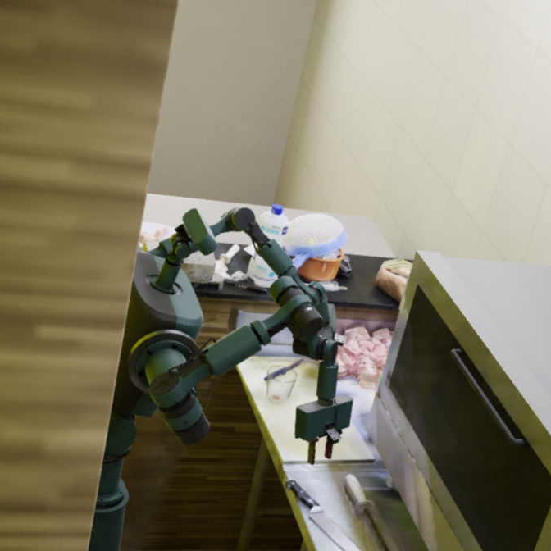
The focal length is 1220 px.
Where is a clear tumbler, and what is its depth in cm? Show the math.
Position in the image: (284, 388)
Opposite edges: (282, 365), (282, 403)
Apparent span = 403 - 365 = 38 px
Physical span: about 10.7 cm
Distance from the camera = focal length * physical span / apparent span = 1220 * 10.7 / 38 = 343.5 cm
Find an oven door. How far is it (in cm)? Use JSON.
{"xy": [443, 378], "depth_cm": 277.0}
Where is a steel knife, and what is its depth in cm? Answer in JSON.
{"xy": [291, 485], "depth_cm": 308.2}
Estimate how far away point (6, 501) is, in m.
1.679
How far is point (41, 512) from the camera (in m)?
1.706
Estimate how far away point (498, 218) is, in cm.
399.2
